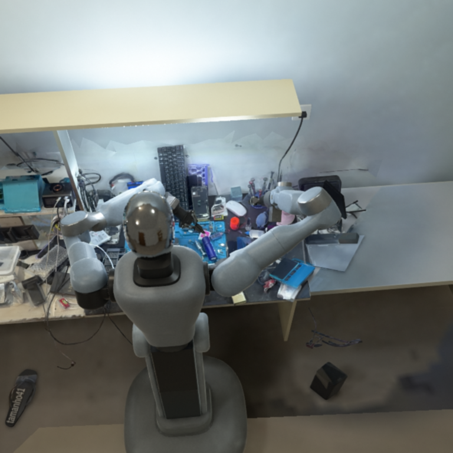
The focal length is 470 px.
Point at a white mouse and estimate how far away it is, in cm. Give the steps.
Pixel: (235, 206)
Edge pixels: (227, 201), (245, 214)
Span in pixels = √((245 - 227)² + (214 - 201)²) = 22 px
Physical span ≈ 11.1 cm
Depth = focal length × physical span / span in pixels = 470 × 11.1 / 22 = 237.1 cm
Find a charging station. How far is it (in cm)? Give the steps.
Pixel: (54, 191)
Edge pixels: (42, 195), (74, 196)
Span in pixels = √((74 - 42)² + (196 - 195)²) = 32 px
Physical span ≈ 12.7 cm
Depth = focal length × physical span / span in pixels = 470 × 12.7 / 32 = 186.5 cm
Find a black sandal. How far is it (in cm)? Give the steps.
Pixel: (16, 410)
Edge pixels: (10, 393), (29, 402)
Span in pixels = √((29 - 10)² + (402 - 393)²) = 21 px
Physical span ≈ 11.2 cm
Depth = focal length × physical span / span in pixels = 470 × 11.2 / 21 = 250.7 cm
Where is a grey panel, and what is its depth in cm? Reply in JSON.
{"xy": [337, 252], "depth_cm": 208.7}
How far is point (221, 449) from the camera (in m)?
2.02
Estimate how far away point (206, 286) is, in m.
1.39
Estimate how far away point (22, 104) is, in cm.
171.5
